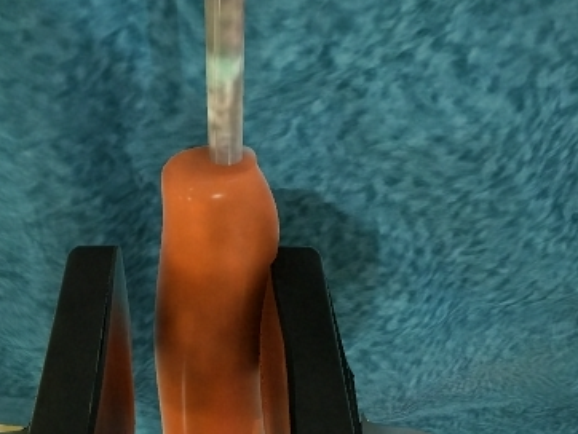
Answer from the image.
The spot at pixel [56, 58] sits 8.4 cm from the camera.
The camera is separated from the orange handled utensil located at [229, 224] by 7.5 cm.
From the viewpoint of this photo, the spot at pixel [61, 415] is 6.3 cm away.
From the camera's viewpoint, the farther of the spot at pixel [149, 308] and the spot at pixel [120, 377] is the spot at pixel [149, 308].
